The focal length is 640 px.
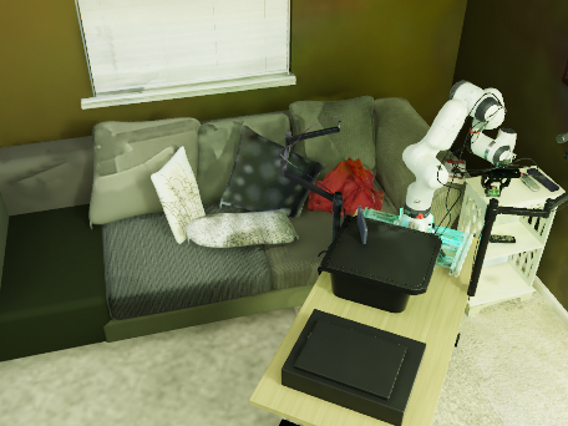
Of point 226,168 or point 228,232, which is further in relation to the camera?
point 226,168

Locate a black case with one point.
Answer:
[375,269]

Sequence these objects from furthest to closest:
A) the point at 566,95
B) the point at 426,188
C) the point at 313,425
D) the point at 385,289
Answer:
the point at 566,95
the point at 426,188
the point at 385,289
the point at 313,425

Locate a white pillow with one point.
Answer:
[177, 197]

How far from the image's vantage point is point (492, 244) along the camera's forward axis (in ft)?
11.115

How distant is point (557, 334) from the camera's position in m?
3.401

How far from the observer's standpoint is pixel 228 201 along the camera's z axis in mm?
3454

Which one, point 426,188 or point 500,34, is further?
point 500,34

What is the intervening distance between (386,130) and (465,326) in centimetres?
122.5

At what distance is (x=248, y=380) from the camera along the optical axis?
3.178 meters

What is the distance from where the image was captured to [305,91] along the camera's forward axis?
4028mm

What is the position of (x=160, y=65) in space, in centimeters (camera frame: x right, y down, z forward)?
(-72.2, -85.9, 370.7)

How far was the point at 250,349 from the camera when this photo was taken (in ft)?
10.942

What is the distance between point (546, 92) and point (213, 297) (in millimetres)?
2035

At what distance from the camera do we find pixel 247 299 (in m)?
3.370

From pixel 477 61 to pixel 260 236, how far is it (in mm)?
1786

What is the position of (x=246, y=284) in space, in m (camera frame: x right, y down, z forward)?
(-0.196, 0.368, 3.271)

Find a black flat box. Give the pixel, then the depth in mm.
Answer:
[390, 365], 2203 mm

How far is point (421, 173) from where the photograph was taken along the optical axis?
8.595ft

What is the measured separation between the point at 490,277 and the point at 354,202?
889mm

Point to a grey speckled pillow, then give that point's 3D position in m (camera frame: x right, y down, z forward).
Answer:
(272,227), at (-0.063, 0.076, 3.394)
